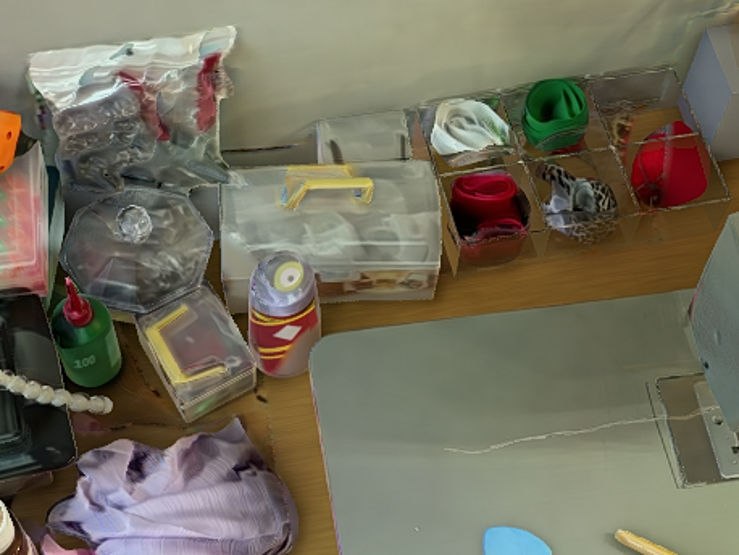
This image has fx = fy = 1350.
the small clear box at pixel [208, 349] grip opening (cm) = 7.4
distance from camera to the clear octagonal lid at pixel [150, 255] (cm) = 106.9
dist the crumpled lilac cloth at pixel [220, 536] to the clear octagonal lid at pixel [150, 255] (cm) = 24.0
